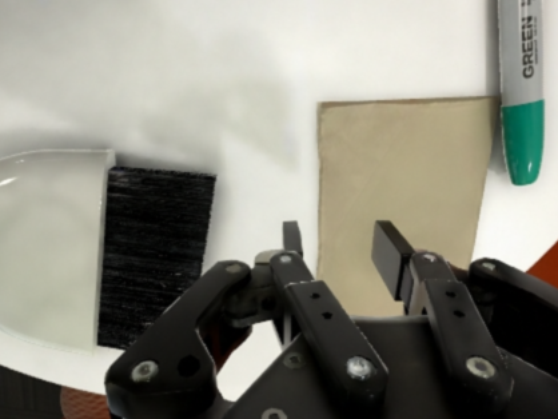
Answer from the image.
Determine the displacement, expressed in the gripper frame, that brings the fingertips to the surface at (x=487, y=38).

9.2 centimetres right; 9.6 centimetres up; 6.1 centimetres forward

Determine the displacement, expressed in the gripper frame, that brings the fingertips to the green marker seen at (x=519, y=20).

9.9 centimetres right; 10.2 centimetres up; 4.6 centimetres forward

Determine the displacement, expressed in the gripper frame, that brings the fingertips to the surface at (x=95, y=24).

12.8 centimetres left; 10.2 centimetres up; 6.2 centimetres forward

